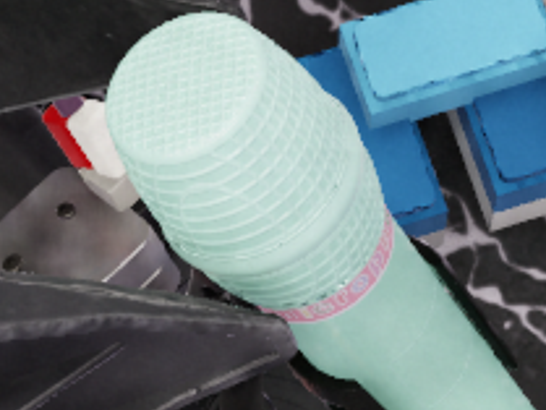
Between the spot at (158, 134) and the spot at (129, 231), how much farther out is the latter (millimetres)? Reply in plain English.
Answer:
The depth of the spot at (129, 231) exceeds that of the spot at (158, 134) by 191mm.
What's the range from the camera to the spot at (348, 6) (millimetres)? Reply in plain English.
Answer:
The range from the camera to the spot at (348, 6) is 1057mm.
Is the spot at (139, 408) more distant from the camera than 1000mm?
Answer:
No.
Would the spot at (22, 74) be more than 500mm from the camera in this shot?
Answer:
Yes.
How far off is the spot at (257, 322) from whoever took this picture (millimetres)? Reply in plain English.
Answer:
The range from the camera to the spot at (257, 322) is 628mm.
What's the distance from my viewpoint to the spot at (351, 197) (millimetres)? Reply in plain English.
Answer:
The distance between the lens and the spot at (351, 197) is 639mm.
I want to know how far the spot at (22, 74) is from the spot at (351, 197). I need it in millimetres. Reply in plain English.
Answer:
From the spot at (22, 74) to the spot at (351, 197) it is 93mm.
